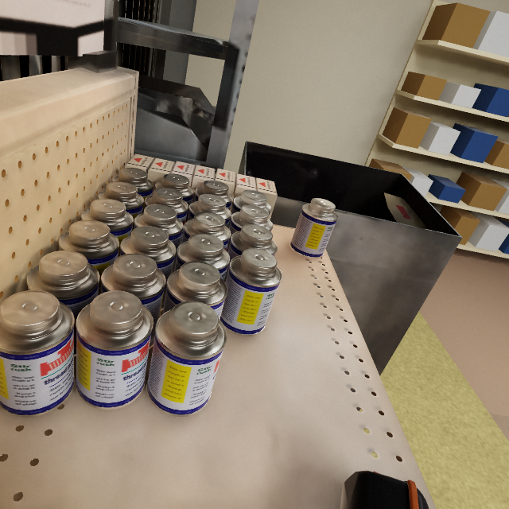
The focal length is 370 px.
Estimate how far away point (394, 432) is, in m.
0.389
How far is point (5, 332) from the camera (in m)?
0.288
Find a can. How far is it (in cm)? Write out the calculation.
Pixel: (305, 231)
Opposite edges: (302, 256), (325, 199)
Size in pixels = √((325 - 302)² + (256 - 199)²) = 61 px
True size ≈ 11.0 cm
Distance = focal length · true size / size in pixels = 370 · 11.0 / 61 = 66.7 cm
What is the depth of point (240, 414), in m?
0.368
